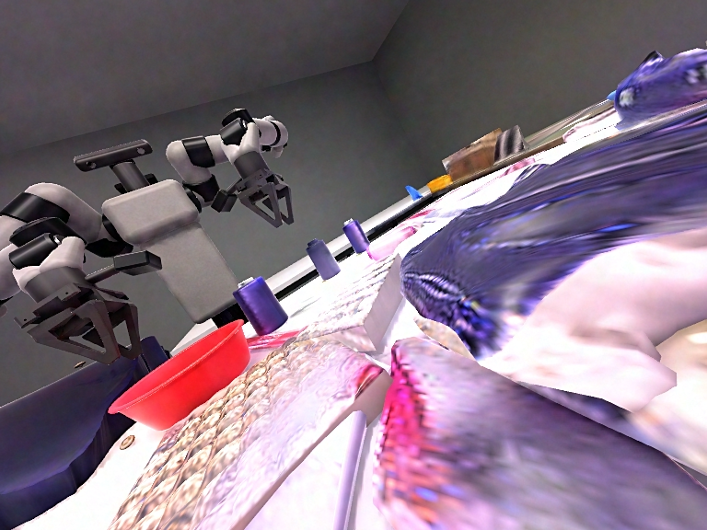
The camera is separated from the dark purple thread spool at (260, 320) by 15.8 inches.
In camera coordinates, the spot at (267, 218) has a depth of 18.6 inches.
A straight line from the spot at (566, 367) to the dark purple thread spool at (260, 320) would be 15.5 inches long.
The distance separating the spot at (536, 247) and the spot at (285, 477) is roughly 6.2 inches.
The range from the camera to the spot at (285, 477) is 4.5 inches.
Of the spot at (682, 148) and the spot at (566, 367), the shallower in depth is the spot at (566, 367).
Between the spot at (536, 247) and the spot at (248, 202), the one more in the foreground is the spot at (536, 247).
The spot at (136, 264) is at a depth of 13.8 inches.
